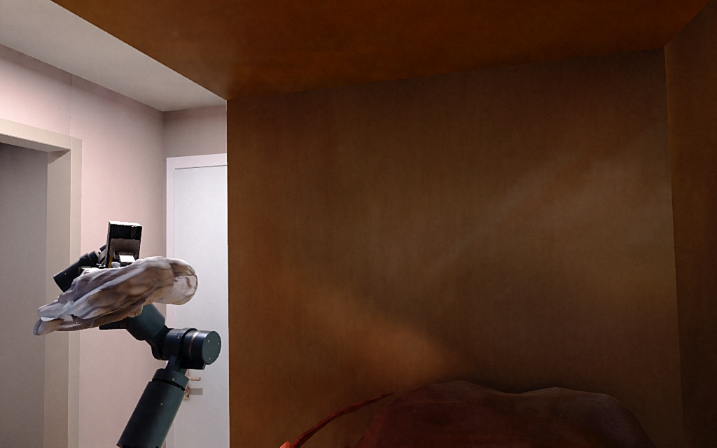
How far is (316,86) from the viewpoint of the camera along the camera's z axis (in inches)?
18.23

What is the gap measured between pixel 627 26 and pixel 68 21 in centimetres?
166.6

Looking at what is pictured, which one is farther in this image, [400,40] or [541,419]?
[400,40]

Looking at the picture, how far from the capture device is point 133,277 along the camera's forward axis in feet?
1.701

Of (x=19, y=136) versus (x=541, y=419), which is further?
(x=19, y=136)

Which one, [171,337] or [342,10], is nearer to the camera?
[342,10]

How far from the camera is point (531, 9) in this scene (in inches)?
12.42

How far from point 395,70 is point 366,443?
35.0 centimetres

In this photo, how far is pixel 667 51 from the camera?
1.235 ft

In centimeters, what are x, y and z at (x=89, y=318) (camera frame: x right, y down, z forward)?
(-31.1, 11.0, 47.8)

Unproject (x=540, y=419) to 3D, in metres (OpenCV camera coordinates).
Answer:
(0.134, 0.144, 0.304)

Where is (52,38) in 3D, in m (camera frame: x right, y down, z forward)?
(-1.108, -0.671, 1.497)

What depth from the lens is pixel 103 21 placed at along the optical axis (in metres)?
0.321

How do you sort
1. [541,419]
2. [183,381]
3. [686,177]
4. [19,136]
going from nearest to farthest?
[541,419]
[686,177]
[183,381]
[19,136]

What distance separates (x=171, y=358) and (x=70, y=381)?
1.202m

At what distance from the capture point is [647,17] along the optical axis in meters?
0.331

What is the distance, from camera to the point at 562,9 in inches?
12.45

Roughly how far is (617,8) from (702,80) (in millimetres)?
88

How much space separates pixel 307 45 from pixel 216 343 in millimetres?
789

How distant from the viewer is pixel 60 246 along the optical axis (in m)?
1.769

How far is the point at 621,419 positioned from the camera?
30.7cm

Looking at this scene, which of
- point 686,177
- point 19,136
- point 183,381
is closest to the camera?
point 686,177

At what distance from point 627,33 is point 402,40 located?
193mm
